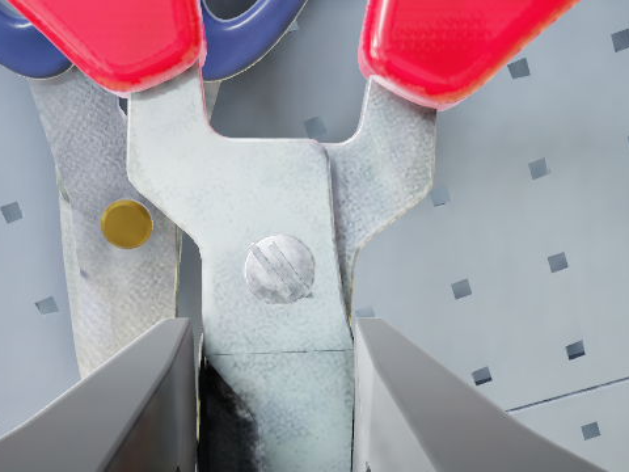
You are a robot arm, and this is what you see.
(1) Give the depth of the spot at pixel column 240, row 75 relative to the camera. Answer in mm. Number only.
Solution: 213
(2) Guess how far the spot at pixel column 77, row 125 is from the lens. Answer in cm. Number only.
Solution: 17.8
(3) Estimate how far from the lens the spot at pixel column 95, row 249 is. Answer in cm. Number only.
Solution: 18.5
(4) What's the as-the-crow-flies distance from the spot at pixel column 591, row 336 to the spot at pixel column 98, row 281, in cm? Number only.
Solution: 12.5
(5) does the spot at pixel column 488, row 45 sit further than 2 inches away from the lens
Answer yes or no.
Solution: yes
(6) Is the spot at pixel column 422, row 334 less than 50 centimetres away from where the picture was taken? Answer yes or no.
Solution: yes
